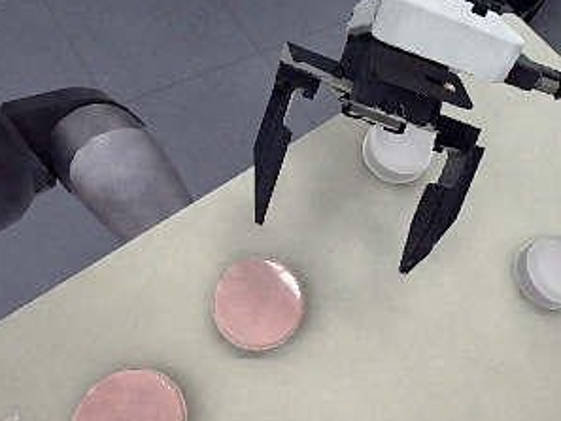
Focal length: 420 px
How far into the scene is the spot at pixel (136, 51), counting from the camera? 1310 mm
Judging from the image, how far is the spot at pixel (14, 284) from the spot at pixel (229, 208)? 928 mm
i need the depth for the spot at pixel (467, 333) 273 mm
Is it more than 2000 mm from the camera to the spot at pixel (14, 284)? nope
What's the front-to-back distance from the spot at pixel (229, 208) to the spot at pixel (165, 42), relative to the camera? 1045 mm
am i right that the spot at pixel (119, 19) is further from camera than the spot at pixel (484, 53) yep
